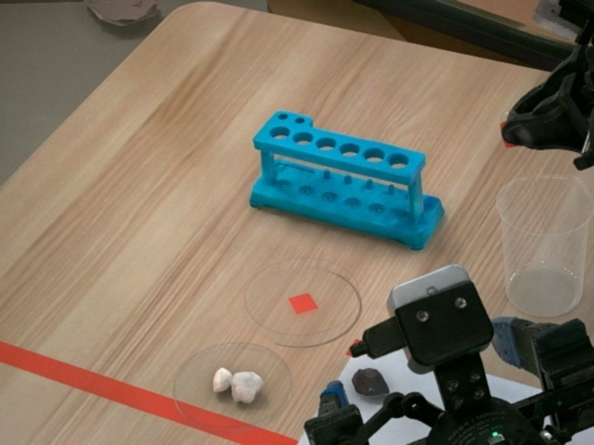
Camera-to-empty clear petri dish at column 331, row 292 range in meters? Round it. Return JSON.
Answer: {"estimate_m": 1.2}
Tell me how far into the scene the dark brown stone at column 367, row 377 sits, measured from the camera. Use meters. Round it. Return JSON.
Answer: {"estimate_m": 1.1}
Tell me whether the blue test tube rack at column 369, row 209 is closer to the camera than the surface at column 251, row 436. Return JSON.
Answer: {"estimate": false}
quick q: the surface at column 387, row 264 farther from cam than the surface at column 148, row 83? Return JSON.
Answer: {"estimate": false}
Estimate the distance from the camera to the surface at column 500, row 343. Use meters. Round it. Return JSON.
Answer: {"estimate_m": 0.8}
